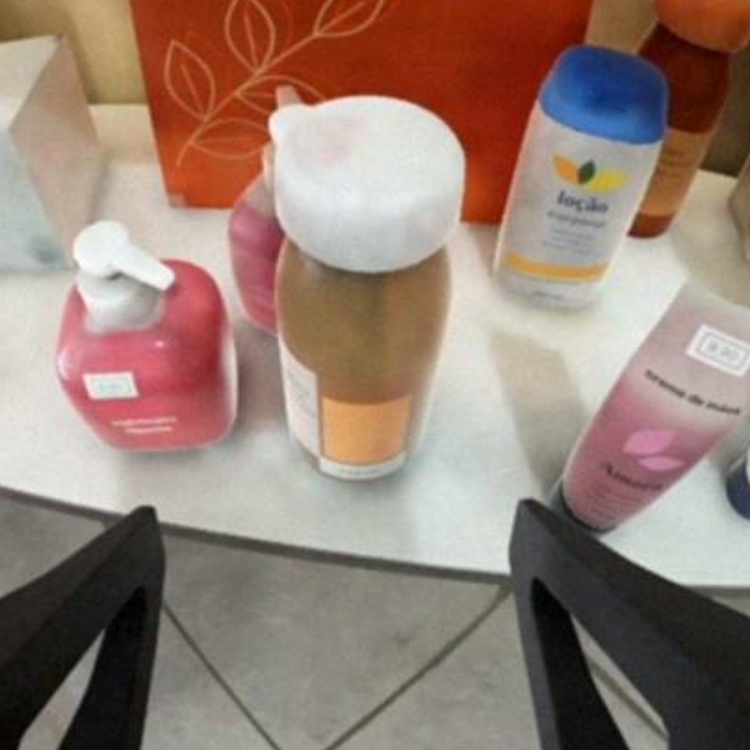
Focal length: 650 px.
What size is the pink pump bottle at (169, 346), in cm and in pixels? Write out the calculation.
Actual size ≈ 7.2 cm
Edges: (55, 346), (233, 346)
Size in the image = 233 − 55 = 178 px
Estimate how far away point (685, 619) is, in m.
0.063
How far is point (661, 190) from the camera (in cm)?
31.6
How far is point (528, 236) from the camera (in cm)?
29.0
